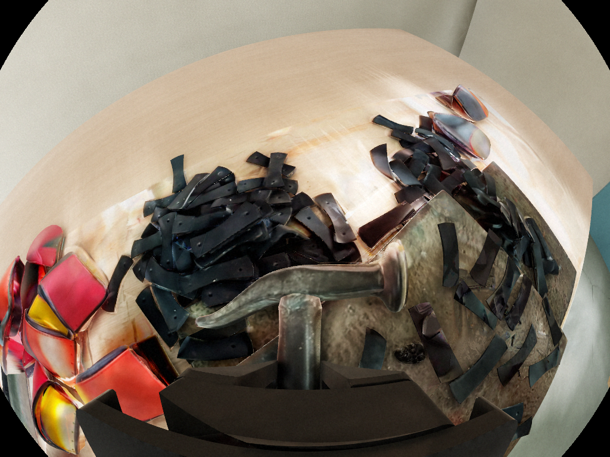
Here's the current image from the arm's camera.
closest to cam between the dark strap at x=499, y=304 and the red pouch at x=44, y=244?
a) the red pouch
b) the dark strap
b
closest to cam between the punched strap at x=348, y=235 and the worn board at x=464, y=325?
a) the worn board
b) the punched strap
a
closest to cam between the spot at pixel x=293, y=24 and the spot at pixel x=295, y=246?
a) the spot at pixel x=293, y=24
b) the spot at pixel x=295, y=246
b
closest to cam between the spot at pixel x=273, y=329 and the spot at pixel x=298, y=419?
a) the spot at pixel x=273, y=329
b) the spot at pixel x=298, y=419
b
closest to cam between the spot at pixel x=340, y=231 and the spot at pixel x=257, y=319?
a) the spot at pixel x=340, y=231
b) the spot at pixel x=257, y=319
b
